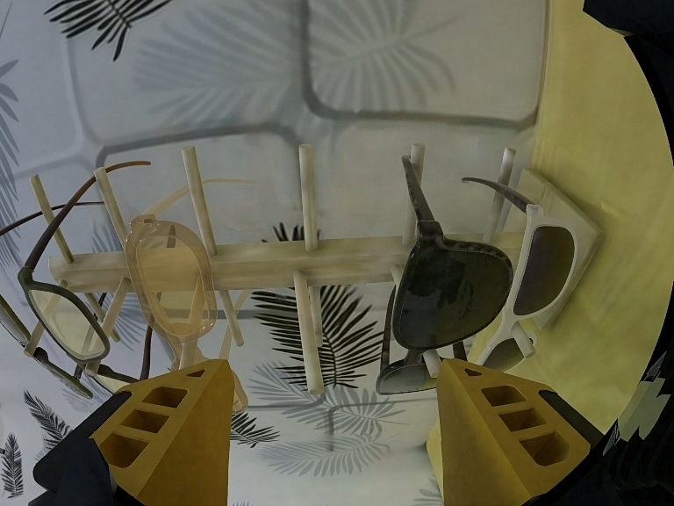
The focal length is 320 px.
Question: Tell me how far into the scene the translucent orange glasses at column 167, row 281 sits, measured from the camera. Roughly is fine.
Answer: 13 centimeters

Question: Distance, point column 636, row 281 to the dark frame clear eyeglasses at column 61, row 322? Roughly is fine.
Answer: 32 centimeters

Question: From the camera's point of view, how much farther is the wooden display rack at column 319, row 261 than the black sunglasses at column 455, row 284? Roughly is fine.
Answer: 7 centimeters

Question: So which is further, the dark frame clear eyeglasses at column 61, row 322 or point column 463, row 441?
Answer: The dark frame clear eyeglasses at column 61, row 322

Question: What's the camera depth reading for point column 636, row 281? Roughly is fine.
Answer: 14 centimeters

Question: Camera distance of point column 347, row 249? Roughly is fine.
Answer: 21 centimeters

